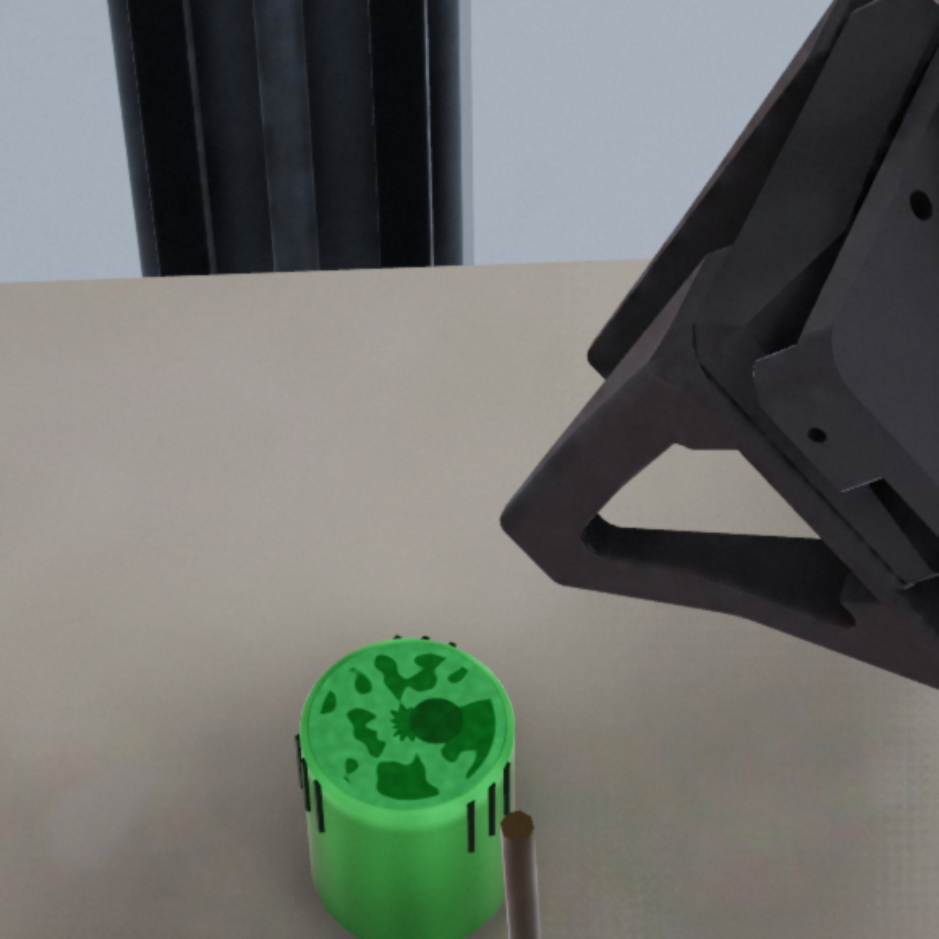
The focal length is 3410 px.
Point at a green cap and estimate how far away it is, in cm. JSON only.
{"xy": [368, 794], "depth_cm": 56.9}
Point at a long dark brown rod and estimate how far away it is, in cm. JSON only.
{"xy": [522, 909], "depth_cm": 37.6}
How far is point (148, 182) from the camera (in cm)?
103.6
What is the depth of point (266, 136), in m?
1.001
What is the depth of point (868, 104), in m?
0.441
